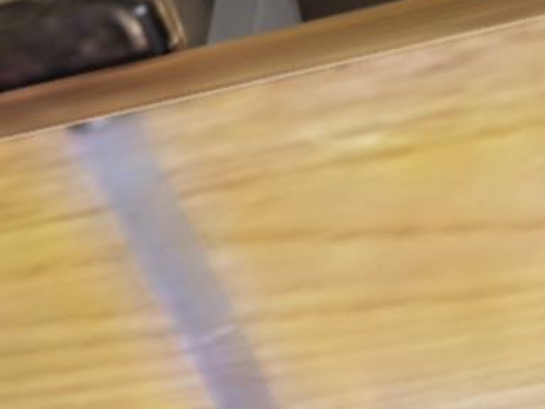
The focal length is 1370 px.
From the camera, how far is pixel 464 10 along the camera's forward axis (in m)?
0.334

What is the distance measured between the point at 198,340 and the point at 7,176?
7.3cm

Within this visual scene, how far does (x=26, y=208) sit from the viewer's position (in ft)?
1.212

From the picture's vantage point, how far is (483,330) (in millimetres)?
384

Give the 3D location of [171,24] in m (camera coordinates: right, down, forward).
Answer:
(-0.026, -0.047, 0.367)

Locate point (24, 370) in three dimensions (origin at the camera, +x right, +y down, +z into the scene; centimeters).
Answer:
(-7.3, 4.9, 40.9)

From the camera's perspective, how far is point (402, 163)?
350 millimetres

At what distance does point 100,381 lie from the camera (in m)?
0.409

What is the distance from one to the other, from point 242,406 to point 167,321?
1.55 inches

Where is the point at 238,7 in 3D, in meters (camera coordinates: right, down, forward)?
(-0.028, -0.167, 1.193)

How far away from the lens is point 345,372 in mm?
399

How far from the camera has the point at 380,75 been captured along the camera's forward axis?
334mm

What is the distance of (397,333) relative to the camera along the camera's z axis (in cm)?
38.8

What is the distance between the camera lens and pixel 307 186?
357 millimetres

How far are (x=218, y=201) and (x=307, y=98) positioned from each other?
0.041 meters
